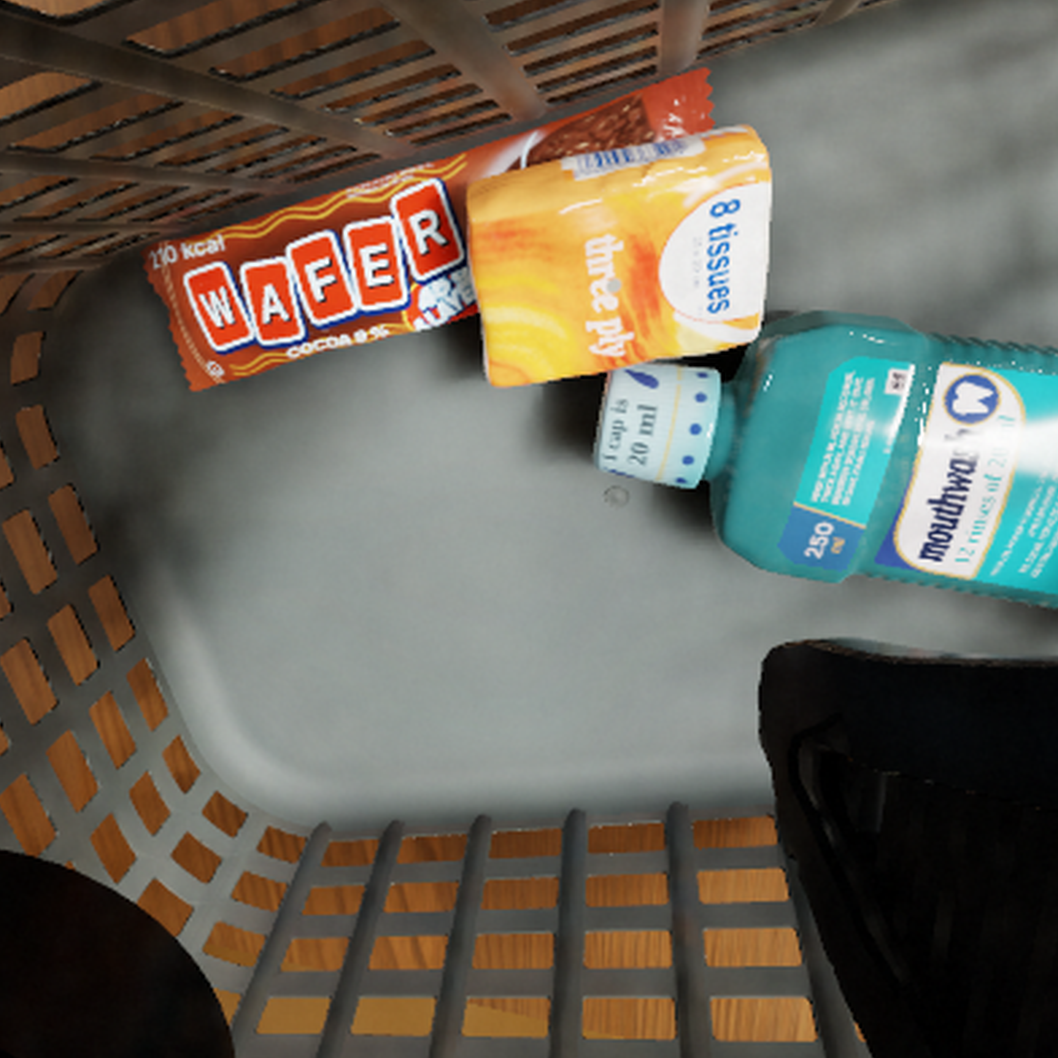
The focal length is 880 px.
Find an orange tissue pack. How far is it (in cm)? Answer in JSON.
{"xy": [694, 222], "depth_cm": 21.5}
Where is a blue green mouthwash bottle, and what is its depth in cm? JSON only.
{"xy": [927, 435], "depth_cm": 22.3}
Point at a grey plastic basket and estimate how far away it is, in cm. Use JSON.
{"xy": [441, 635], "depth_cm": 32.6}
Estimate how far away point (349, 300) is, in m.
0.27
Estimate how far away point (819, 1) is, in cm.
18.9
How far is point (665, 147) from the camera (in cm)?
21.6
